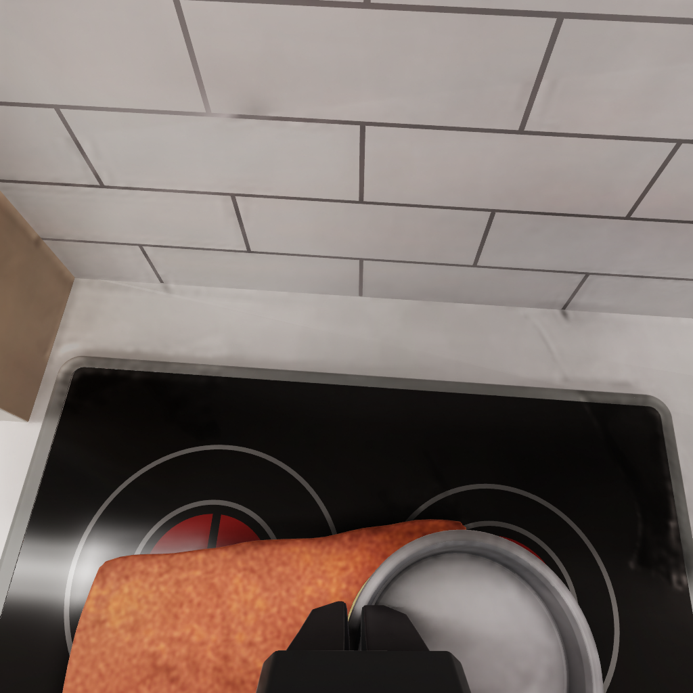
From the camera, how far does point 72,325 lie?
0.864 feet

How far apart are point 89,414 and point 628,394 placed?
0.238m

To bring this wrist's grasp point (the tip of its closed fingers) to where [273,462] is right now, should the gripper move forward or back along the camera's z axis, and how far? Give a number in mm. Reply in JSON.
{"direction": "forward", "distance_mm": 89}

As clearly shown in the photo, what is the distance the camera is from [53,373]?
0.253 metres

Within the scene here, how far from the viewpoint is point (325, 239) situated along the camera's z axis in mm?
230

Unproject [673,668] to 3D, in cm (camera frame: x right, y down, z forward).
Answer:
(12.0, 11.8, 19.9)

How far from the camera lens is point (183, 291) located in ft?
0.889

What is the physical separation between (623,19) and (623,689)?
0.713 feet

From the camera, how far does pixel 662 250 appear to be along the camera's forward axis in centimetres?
22.0

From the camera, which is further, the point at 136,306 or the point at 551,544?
the point at 136,306

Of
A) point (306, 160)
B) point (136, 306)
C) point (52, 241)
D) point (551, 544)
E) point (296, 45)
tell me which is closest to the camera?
point (296, 45)

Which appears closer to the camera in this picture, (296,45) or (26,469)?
(296,45)

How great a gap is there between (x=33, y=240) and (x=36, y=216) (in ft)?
0.046

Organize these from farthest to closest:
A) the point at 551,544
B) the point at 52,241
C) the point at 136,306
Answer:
the point at 136,306
the point at 52,241
the point at 551,544

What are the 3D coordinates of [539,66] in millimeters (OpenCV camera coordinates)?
(54, -78, 151)

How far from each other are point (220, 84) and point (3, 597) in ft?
0.668

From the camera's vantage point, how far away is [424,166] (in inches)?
7.40

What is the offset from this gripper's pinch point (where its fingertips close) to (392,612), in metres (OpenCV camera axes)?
(0.009, -0.011, -0.005)

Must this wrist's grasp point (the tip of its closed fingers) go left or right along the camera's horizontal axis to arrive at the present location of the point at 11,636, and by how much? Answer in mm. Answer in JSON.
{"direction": "left", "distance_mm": 127}

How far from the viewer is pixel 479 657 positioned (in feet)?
0.475

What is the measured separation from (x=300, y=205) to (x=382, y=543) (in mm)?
134

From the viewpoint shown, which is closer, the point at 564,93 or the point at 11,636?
the point at 564,93

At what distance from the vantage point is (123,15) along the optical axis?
0.147 metres

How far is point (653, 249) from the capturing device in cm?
21.9

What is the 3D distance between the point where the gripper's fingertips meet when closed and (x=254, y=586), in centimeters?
7.2

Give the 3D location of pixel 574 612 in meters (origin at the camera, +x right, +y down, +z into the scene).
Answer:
(0.059, 0.069, 0.141)

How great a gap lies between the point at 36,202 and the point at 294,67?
131 millimetres
